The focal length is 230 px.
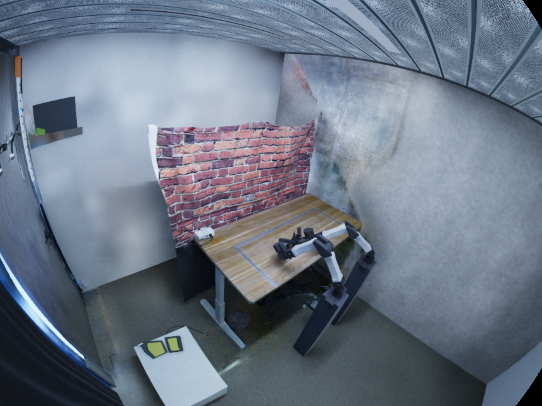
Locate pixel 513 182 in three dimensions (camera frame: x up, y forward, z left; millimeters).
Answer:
(142, 1062, -1908)

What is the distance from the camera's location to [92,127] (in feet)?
4.36

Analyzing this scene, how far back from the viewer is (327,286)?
2522 mm

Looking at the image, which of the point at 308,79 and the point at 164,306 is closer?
the point at 164,306

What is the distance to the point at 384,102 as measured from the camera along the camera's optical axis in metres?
1.74

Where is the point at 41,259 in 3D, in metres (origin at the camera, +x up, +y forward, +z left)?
(-0.399, 0.947, 1.525)

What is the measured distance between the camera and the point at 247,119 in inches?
95.42

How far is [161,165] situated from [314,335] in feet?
5.40

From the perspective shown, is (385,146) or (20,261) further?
(385,146)

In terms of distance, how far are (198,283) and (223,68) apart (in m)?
2.10

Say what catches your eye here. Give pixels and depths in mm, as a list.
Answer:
- large white block (165, 368): 1252 mm

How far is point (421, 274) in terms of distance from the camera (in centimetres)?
184.4

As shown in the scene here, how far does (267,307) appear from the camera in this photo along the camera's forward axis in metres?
2.21

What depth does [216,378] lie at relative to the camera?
4.214 ft

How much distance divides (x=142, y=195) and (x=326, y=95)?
6.835 ft

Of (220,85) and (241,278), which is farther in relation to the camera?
(220,85)

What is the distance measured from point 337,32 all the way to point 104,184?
6.875 ft

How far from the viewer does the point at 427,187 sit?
1.67 m
